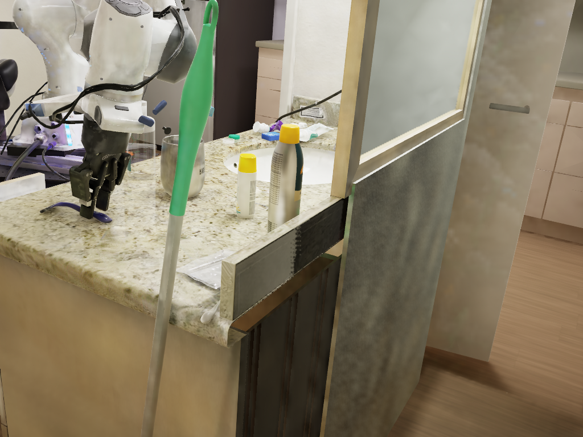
1. Roughly how far is the stick at (197,88) from the white bottle at (246,185) in the actual scene, in feet?
1.4 feet
2. Roughly how far is the spot at pixel (535,20) from the spot at pixel (282,384) in the actual scene, in feet?
4.6 feet
3. Roughly how far is the grey spray can at (285,164) from the white tube at (317,131) in the actual scene, in feet?
2.6 feet
4. Roughly how far is the spot at pixel (462,353) from the spot at pixel (455,168) in the actual scene, in feet?
2.7 feet
5. Roughly how far is the spot at pixel (518,217) from the spot at pixel (364,219) in the actual scene, in feet?
3.5 feet
